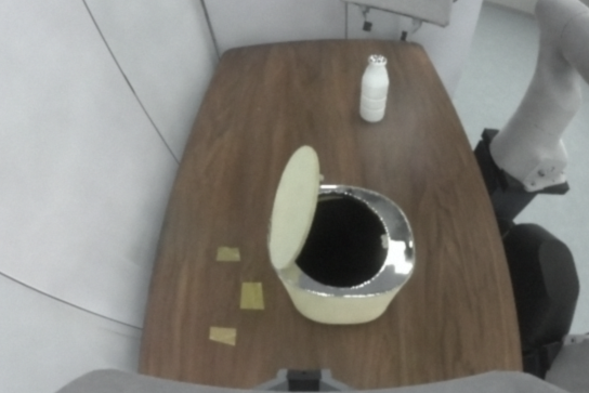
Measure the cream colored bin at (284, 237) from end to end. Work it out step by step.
True size ~ 14.1 cm
Edge pixels: (272, 208), (397, 291)
Size in pixels = sqrt((397 - 272)**2 + (291 - 208)**2) = 150 px
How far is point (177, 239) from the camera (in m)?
0.466
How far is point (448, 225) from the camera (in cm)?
44.3
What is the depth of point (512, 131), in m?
0.481
